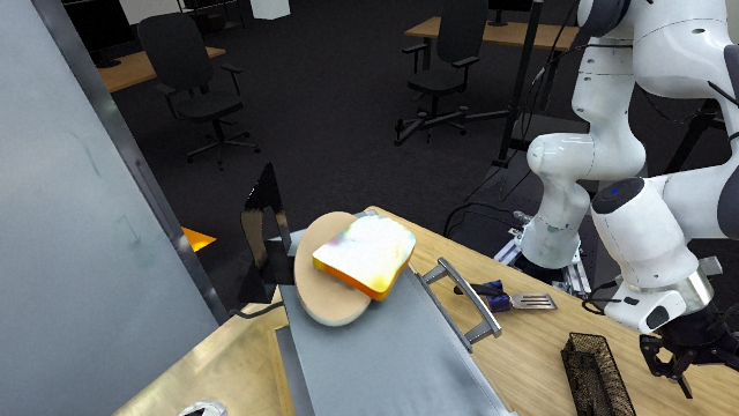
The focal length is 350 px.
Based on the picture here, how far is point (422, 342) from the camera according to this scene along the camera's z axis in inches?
16.77

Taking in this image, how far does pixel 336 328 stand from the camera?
444 mm

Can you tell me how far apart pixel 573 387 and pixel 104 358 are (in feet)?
3.977

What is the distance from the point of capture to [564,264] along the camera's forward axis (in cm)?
100.9

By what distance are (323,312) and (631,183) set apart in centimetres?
44.4

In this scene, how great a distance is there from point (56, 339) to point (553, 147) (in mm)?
1322

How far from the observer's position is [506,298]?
27.70 inches

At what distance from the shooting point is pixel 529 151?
865 millimetres

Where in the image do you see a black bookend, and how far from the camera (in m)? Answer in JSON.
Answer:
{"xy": [275, 261], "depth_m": 0.530}

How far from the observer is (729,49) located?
45.6cm

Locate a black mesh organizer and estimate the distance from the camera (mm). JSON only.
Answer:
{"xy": [565, 356], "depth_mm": 638}

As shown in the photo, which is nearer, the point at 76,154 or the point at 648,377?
the point at 648,377

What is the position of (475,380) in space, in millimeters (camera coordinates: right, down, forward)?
(118, 193, 389)

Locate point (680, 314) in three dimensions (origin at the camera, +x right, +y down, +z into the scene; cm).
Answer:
(41.6, 14.3, 46.6)

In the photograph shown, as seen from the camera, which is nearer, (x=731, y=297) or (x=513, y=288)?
(x=513, y=288)

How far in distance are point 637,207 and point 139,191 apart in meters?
1.164

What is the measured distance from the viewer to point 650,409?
0.582 metres

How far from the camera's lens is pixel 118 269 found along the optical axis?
3.300ft
